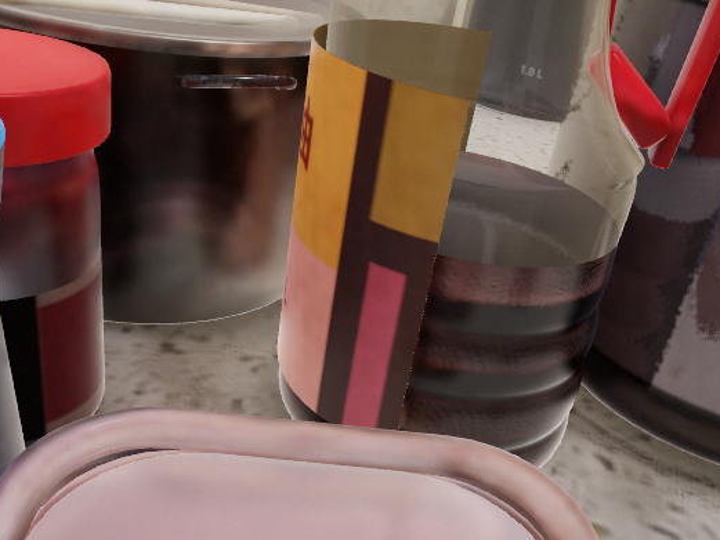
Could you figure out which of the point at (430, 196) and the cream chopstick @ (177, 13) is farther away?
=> the cream chopstick @ (177, 13)
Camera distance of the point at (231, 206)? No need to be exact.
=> 30 cm
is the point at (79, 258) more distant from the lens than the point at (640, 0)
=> no
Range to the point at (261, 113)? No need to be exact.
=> 29 cm
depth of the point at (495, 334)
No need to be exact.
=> 22 cm
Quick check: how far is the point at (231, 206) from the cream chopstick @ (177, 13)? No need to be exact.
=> 8 cm
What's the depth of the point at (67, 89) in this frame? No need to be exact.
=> 20 cm
